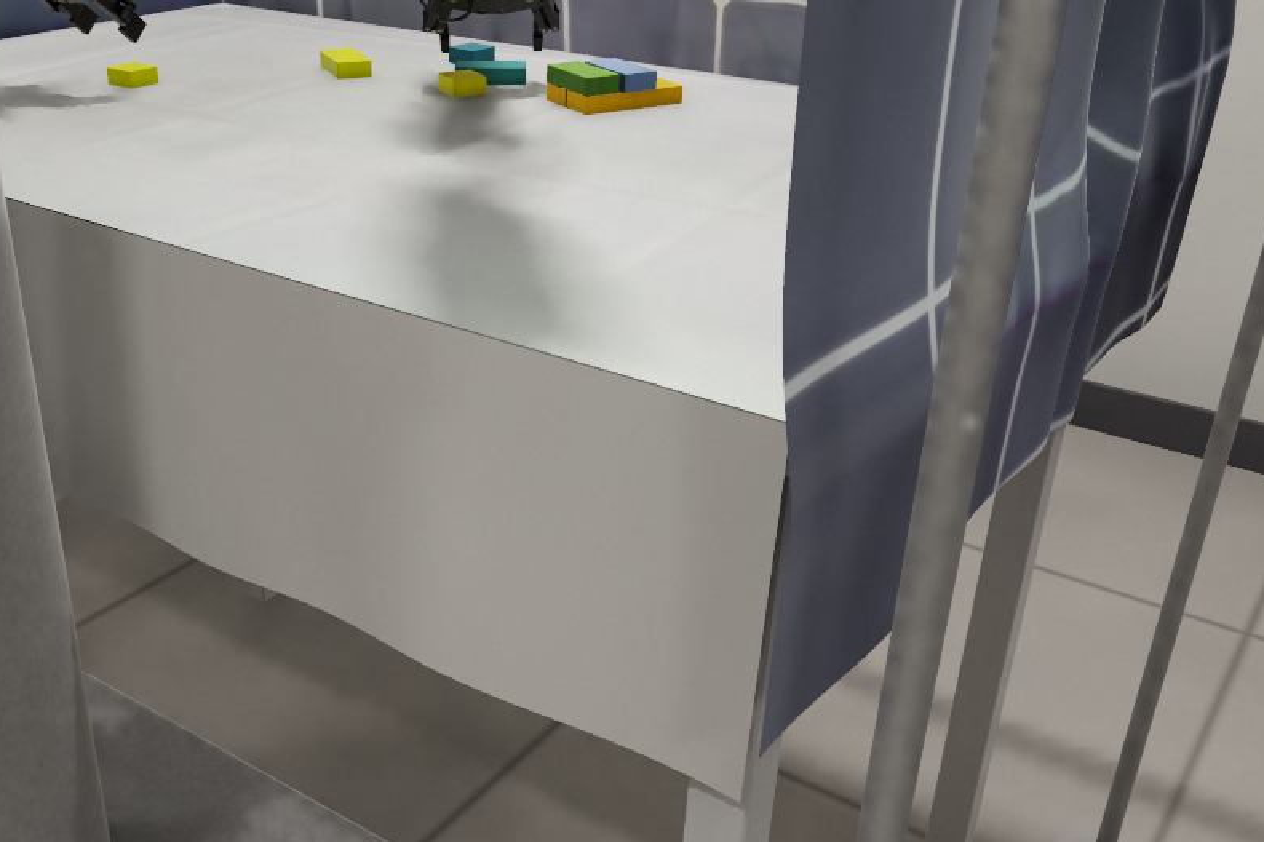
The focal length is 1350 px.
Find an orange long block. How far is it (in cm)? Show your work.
Position in the image: (590, 103)
Endpoints: (567, 104), (682, 89)
Apparent span = sqrt((682 - 567)**2 + (104 - 89)**2) = 116 px
True span ~ 9.4 cm
Depth = focal length * true span / apparent span = 1350 * 9.4 / 116 = 109.4 cm
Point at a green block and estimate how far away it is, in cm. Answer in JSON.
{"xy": [593, 77], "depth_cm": 103.2}
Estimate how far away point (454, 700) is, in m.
1.589
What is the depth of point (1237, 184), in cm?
198.3
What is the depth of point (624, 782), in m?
1.464
